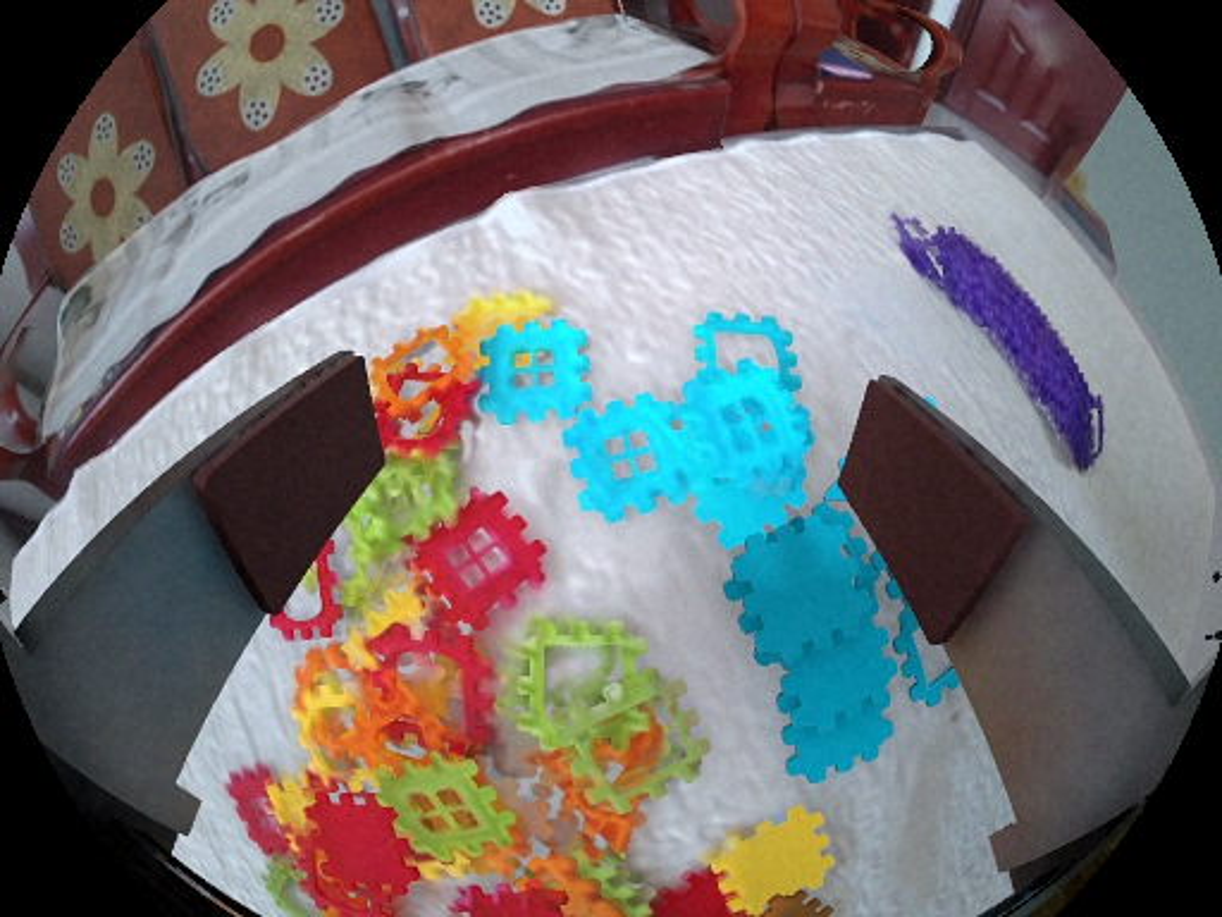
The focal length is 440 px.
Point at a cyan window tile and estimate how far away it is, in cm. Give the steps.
Pixel: (571, 395)
Edges: (477, 376), (588, 366)
Apparent size = sqrt((588 - 477)^2 + (376 - 366)^2) = 111 px
Actual size ≈ 5.5 cm
Distance from the camera = focal length * actual size / apparent size = 440 * 5.5 / 111 = 21.8 cm
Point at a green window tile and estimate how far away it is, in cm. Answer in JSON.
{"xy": [435, 777], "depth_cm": 13.5}
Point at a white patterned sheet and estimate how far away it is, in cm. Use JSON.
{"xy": [325, 156], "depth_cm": 51.3}
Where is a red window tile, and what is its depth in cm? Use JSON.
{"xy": [507, 579], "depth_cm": 17.7}
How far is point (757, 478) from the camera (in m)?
0.186
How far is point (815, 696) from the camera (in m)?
0.149
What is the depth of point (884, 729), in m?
0.146
